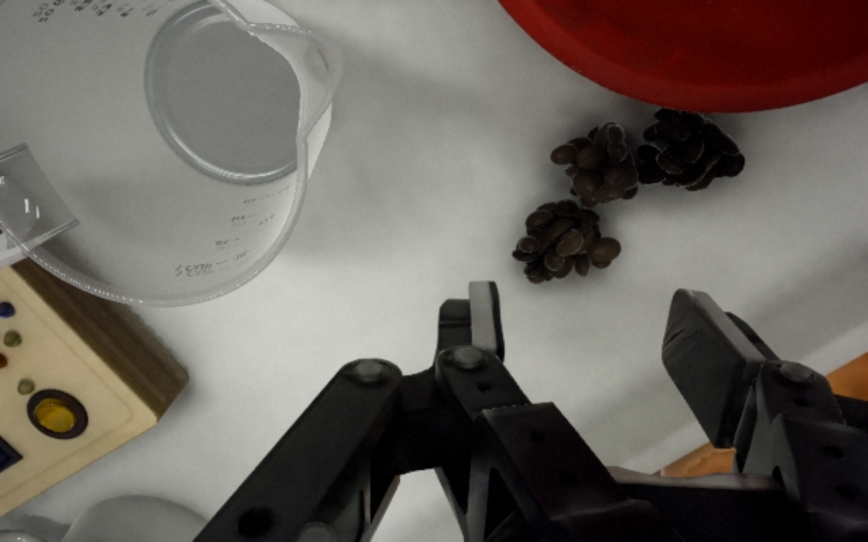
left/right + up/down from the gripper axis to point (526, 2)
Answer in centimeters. It's 1.5 cm to the left and 7.5 cm up.
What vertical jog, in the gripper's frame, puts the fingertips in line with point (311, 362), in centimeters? It's 6.7 cm down.
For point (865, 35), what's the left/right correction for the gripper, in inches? It comes to 3.0 in to the right.
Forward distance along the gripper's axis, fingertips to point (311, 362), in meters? Estimated 0.083 m.
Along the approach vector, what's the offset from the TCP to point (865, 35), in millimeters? 33 mm.
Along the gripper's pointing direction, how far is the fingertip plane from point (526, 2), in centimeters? 2.5 cm along the approach axis.
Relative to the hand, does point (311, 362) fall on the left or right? Left.
